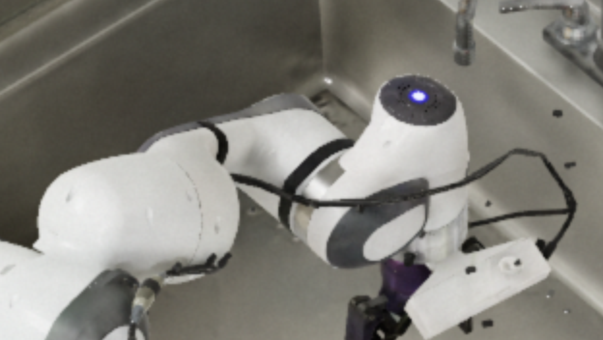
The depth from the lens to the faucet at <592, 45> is 4.61m.
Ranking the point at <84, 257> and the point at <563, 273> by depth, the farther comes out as the point at <563, 273>.
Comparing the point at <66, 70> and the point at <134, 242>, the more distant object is the point at <66, 70>.
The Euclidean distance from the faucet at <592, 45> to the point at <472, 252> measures 0.49m.
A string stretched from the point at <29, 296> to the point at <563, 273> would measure 1.18m.
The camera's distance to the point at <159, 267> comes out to 3.75m.
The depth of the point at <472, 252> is 4.18m.
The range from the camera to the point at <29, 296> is 3.67m.
